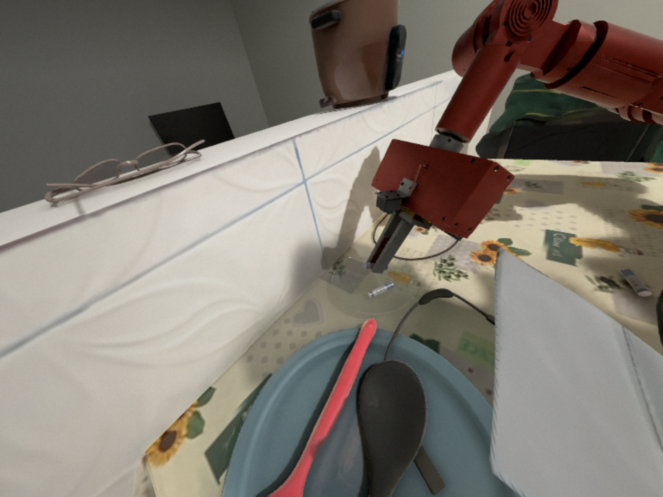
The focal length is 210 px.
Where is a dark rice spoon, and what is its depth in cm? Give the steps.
Location: (399, 425)
Opposite edges: (361, 428), (425, 428)
Apparent size = 425 - 361 = 64 px
Actual size ≈ 6.1 cm
Distance from the camera = focal length * actual size / apparent size = 210 * 6.1 / 64 = 20.0 cm
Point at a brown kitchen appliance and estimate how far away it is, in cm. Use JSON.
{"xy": [363, 39], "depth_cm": 35.5}
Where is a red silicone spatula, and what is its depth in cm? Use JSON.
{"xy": [353, 359], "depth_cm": 25.1}
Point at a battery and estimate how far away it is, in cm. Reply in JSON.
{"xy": [629, 277], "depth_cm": 28.7}
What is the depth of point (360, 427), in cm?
21.6
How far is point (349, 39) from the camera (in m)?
0.356
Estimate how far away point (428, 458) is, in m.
0.185
